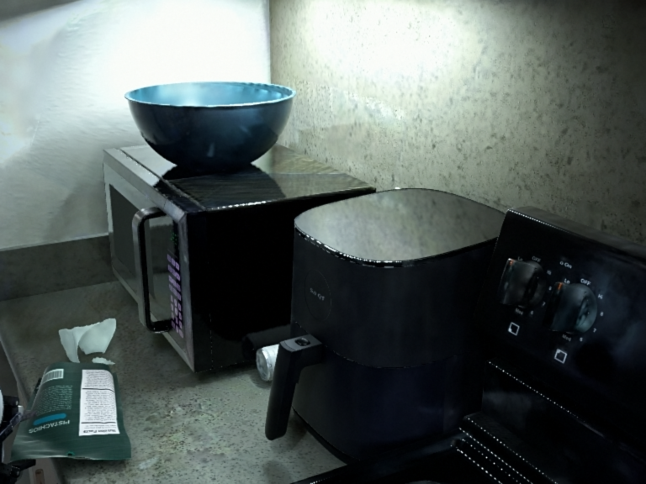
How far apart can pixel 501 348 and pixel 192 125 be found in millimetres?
610

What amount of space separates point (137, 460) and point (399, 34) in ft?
2.446

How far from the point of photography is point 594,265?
830 mm

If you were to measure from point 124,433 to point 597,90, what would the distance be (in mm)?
740

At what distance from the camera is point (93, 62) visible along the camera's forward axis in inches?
59.55

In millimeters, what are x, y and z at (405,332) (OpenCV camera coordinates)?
(97, 107, 949)

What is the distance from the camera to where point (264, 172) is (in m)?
1.364

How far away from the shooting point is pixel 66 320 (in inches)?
57.50

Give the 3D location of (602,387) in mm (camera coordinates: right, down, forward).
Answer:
(280, 146, 802)

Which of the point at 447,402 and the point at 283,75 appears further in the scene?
the point at 283,75

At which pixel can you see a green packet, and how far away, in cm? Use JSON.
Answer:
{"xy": [74, 427], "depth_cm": 106.3}

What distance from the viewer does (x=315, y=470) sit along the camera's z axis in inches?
40.49

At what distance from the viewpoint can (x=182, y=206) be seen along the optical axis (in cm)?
117.2

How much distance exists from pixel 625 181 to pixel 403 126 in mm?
447

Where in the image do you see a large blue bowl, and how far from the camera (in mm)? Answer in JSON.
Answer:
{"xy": [249, 127], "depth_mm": 1288}

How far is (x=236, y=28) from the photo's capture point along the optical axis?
5.340 feet

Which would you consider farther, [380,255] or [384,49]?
[384,49]

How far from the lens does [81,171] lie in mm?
1562

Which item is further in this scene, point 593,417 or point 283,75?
point 283,75

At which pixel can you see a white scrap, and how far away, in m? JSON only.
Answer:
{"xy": [99, 337], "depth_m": 1.339}
